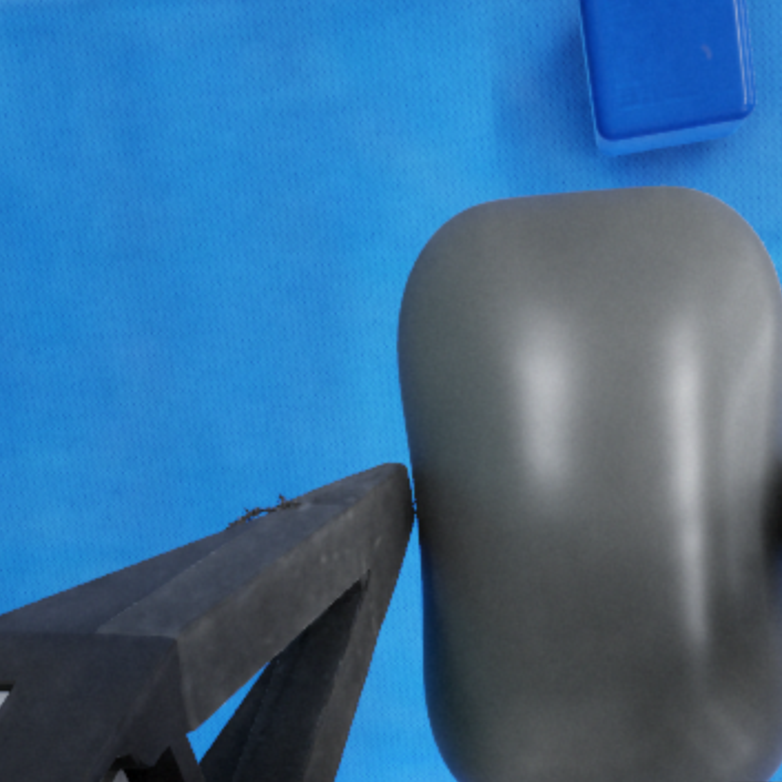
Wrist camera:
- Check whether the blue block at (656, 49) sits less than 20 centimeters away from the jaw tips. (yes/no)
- yes
